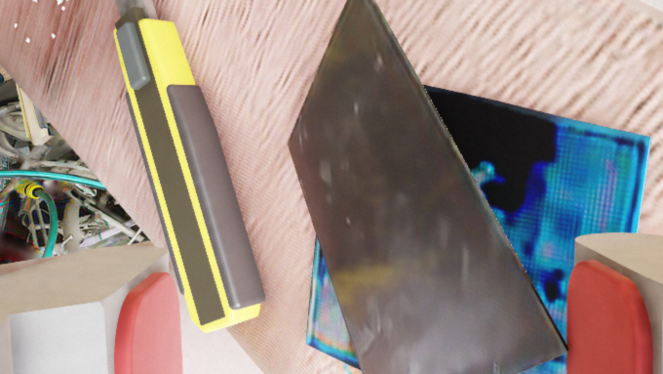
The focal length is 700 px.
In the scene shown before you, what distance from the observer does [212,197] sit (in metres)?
0.251

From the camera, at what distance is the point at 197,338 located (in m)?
0.384

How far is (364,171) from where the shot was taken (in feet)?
0.621

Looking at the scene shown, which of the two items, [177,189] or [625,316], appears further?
[177,189]

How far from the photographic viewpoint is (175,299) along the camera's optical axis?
0.415 ft

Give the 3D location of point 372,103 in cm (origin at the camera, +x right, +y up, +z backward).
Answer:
(1.0, 2.1, -17.7)

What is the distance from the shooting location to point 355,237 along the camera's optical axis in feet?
0.666

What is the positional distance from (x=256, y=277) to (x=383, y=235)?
8.1 cm

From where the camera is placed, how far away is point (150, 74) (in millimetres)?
265

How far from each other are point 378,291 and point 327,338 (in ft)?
0.153

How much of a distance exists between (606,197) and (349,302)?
83 mm

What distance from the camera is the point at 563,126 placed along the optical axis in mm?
177

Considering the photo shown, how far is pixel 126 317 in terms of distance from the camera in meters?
0.102

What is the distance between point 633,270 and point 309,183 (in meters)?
0.134

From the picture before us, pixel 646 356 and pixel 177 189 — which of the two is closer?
pixel 646 356

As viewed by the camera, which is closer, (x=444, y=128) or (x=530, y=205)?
(x=444, y=128)

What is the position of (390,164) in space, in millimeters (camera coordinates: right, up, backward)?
(15, 6, -175)
